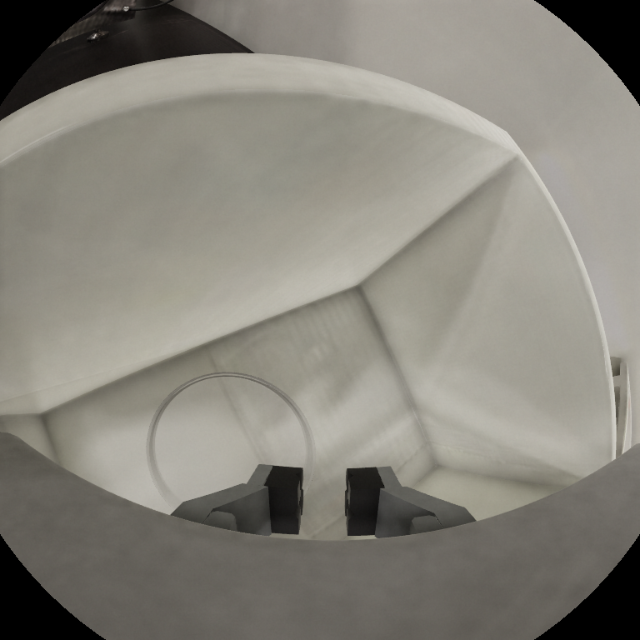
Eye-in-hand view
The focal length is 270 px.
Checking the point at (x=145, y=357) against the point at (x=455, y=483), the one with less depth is the point at (x=145, y=357).
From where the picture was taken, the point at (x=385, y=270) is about 5.1 in away.
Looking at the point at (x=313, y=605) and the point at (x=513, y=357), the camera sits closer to the point at (x=313, y=605).
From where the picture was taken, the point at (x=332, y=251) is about 3.0 in away.
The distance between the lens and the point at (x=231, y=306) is 3.2 in.
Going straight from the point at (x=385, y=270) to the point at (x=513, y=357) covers 2.9 in.
